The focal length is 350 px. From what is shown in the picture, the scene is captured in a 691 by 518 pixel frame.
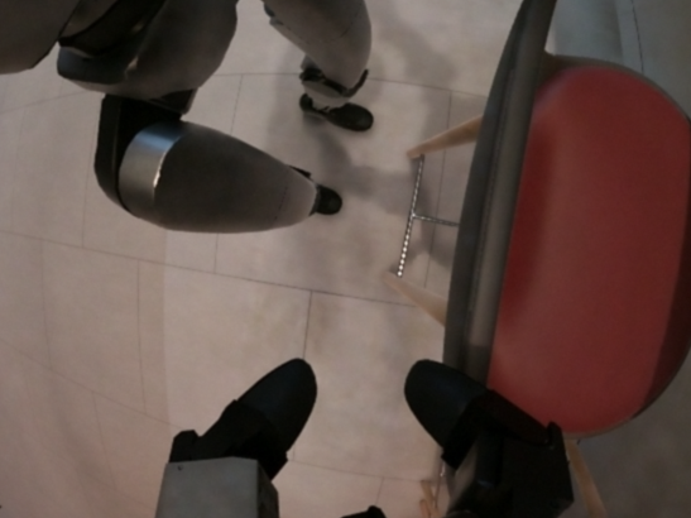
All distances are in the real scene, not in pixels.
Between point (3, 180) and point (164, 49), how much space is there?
1810 mm

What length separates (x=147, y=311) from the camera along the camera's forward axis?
1025mm

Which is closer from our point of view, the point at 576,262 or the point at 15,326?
the point at 576,262

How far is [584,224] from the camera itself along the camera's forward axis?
0.917 ft

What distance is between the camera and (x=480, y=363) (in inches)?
4.41

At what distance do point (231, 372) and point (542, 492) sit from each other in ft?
3.519

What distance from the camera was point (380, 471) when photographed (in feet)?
3.252

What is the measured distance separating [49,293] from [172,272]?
0.713 meters

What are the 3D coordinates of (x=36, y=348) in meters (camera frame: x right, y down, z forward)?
(-1.456, 0.406, 1.144)

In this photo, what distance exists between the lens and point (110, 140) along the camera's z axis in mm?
217

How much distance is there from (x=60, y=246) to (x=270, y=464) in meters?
1.463

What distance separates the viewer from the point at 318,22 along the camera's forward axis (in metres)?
0.298

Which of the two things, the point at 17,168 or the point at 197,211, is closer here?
the point at 197,211

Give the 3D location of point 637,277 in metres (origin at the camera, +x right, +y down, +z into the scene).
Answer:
(0.308, 0.017, 0.278)

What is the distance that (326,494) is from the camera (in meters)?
1.027

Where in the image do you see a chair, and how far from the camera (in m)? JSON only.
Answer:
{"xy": [594, 317], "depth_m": 0.286}

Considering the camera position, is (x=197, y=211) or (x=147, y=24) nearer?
(x=147, y=24)

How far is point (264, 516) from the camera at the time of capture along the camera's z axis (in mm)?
71
